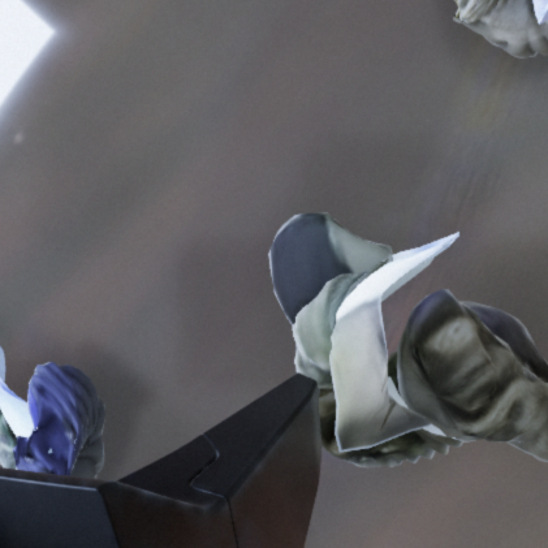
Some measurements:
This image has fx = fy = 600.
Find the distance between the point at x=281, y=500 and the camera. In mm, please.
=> 79
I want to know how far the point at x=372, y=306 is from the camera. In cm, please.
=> 7
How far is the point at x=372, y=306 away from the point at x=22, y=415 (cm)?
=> 10
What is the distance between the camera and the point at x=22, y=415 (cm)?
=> 13
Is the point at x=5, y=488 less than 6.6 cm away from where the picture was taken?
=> yes
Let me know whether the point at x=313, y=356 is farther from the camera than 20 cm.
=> no
